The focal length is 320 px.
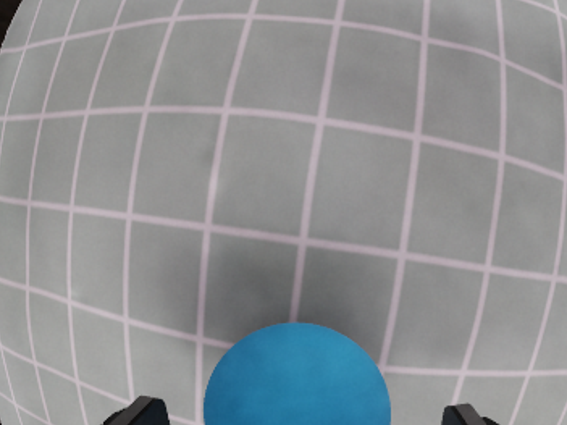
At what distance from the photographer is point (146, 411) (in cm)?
7.3

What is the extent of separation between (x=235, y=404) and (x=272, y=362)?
0.01 metres

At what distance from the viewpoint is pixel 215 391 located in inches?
3.04

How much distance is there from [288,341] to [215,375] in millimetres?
24

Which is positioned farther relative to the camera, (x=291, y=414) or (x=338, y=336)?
(x=338, y=336)

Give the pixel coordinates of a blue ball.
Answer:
(317, 417)

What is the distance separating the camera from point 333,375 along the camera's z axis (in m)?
0.07

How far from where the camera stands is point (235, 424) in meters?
0.07

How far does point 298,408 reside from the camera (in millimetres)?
65

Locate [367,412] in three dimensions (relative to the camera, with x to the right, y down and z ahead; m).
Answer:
(0.020, 0.051, 0.068)

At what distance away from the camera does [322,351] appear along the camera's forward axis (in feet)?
0.26

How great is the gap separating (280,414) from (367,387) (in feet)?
0.08

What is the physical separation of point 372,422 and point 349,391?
11mm

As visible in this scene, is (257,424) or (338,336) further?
(338,336)

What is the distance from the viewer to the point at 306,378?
0.232ft

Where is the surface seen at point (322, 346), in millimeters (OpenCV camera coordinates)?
(10, 36, 81)

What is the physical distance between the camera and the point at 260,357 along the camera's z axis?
7.8cm
